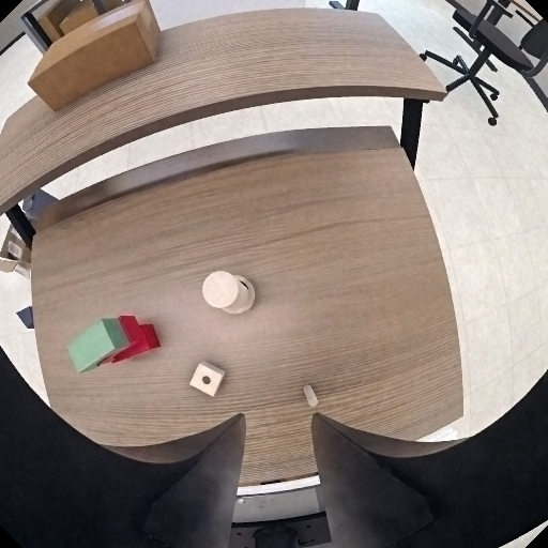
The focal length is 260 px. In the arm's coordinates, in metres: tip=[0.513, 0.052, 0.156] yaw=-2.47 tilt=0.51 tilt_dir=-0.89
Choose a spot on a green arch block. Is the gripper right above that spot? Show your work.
Green arch block: at (85, 351)
Spot straight below the gripper: (276, 356)
Offset right in the image ≈ -0.184 m
Offset up in the image ≈ 0.005 m
Image right, in the arm's axes = (cos(yaw), sin(yaw)) = (cos(-2.47), sin(-2.47)) = (-0.783, -0.622)
Image up, in the arm's axes = (-sin(yaw), cos(yaw)) = (0.622, -0.783)
Move = offset right · image right + offset up · image up = -0.184 · (-0.783, -0.622) + 0.005 · (0.622, -0.783) = (0.147, 0.111) m
New position = tip + move = (0.513, 0.052) + (0.147, 0.111) = (0.660, 0.163) m
Distance to move = √(0.147² + 0.111²) = 0.184 m
Lined up (within 0.02 m)? 0.184 ≥ 0.02, so no
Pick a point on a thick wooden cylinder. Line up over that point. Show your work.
Thick wooden cylinder: at (224, 295)
Spot straight below the gripper: (276, 356)
Offset right in the image ≈ -0.042 m
Offset up in the image ≈ 0.063 m
Image right, in the arm's axes = (cos(yaw), sin(yaw)) = (cos(-2.47), sin(-2.47)) = (-0.783, -0.622)
Image up, in the arm's axes = (-sin(yaw), cos(yaw)) = (0.622, -0.783)
Move = offset right · image right + offset up · image up = -0.042 · (-0.783, -0.622) + 0.063 · (0.622, -0.783) = (0.072, -0.023) m
New position = tip + move = (0.513, 0.052) + (0.072, -0.023) = (0.585, 0.029) m
Distance to move = √(0.072² + (-0.023)²) = 0.076 m
Lined up already (within 0.02 m)? 0.076 ≥ 0.02, so no
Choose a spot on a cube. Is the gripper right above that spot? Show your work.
Cube: at (211, 374)
Spot straight below the gripper: (276, 356)
Offset right in the image ≈ -0.071 m
Offset up in the image ≈ -0.019 m
Image right, in the arm's axes = (cos(yaw), sin(yaw)) = (cos(-2.47), sin(-2.47)) = (-0.783, -0.622)
Image up, in the arm's axes = (-sin(yaw), cos(yaw)) = (0.622, -0.783)
Move = offset right · image right + offset up · image up = -0.071 · (-0.783, -0.622) + (-0.019) · (0.622, -0.783) = (0.044, 0.059) m
New position = tip + move = (0.513, 0.052) + (0.044, 0.059) = (0.557, 0.111) m
Distance to move = √(0.044² + 0.059²) = 0.074 m
Lined up (within 0.02 m)? 0.074 ≥ 0.02, so no
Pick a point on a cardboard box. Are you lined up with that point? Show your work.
Cardboard box: at (66, 75)
Spot straight below the gripper: (276, 356)
Offset right in the image ≈ -0.232 m
Offset up in the image ≈ 0.289 m
Image right, in the arm's axes = (cos(yaw), sin(yaw)) = (cos(-2.47), sin(-2.47)) = (-0.783, -0.622)
Image up, in the arm's axes = (-sin(yaw), cos(yaw)) = (0.622, -0.783)
Move = offset right · image right + offset up · image up = -0.232 · (-0.783, -0.622) + 0.289 · (0.622, -0.783) = (0.361, -0.082) m
New position = tip + move = (0.513, 0.052) + (0.361, -0.082) = (0.874, -0.030) m
Distance to move = √(0.361² + (-0.082)²) = 0.370 m
Lined up (within 0.02 m)? 0.370 ≥ 0.02, so no
